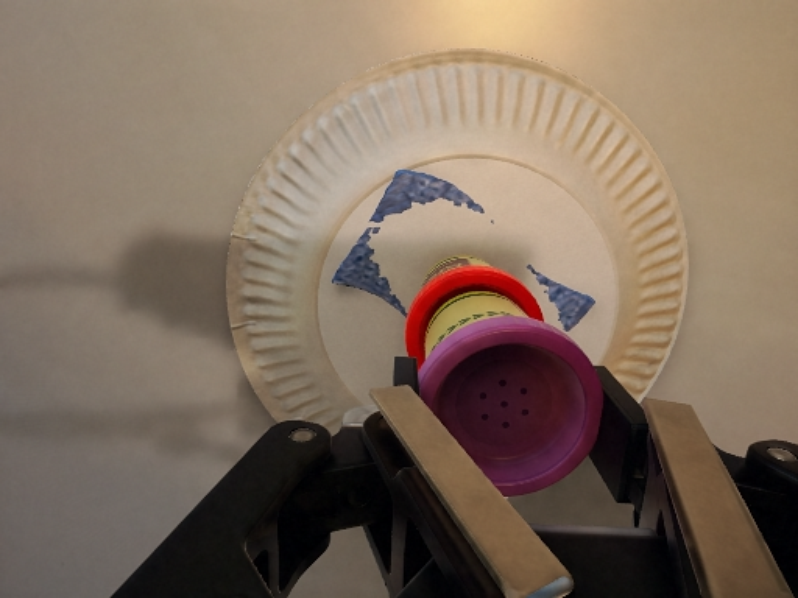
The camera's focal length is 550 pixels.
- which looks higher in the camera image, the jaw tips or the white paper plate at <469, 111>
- the white paper plate at <469, 111>
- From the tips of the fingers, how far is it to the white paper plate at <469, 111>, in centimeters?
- 12.9cm
